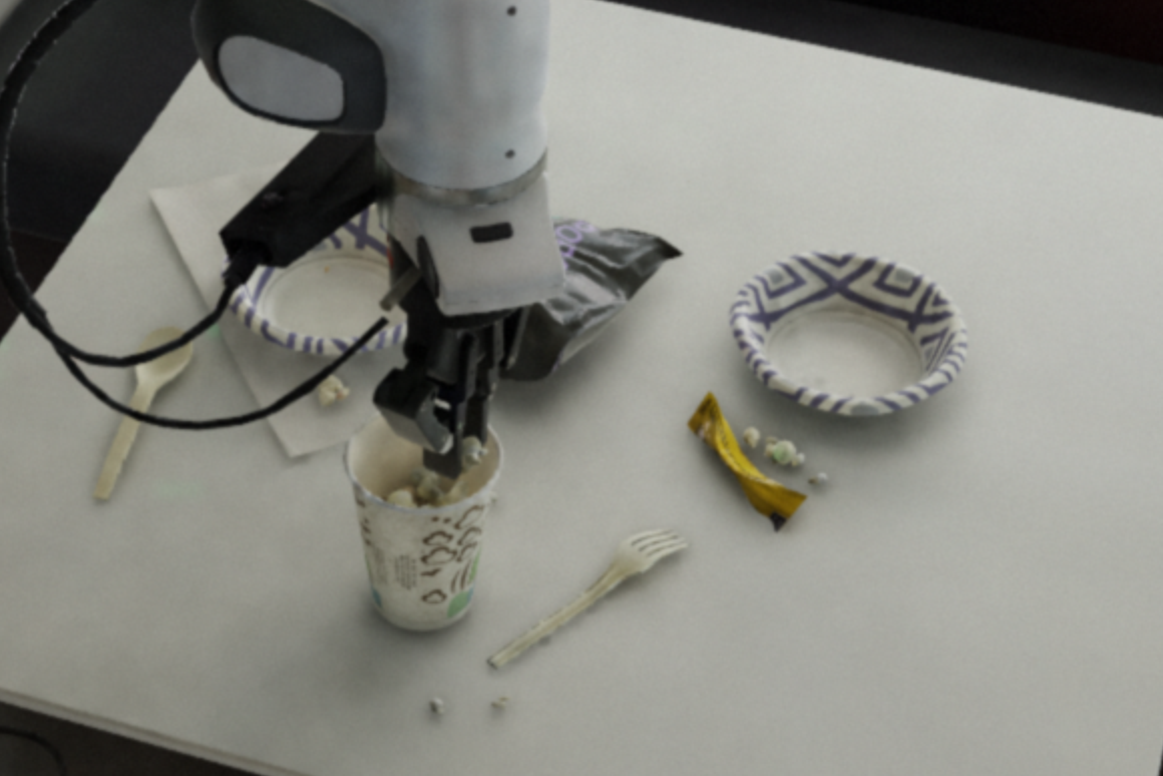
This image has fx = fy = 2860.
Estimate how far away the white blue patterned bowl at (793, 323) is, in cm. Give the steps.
True size ≈ 14.8 cm
Edges: (734, 333), (966, 333)
Size in pixels = 966 - 734 = 232 px
Distance from the camera = focal length * true size / size in pixels = 2860 * 14.8 / 232 = 182.4 cm
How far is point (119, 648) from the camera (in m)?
1.65
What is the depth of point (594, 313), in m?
1.81
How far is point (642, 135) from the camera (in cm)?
202.5
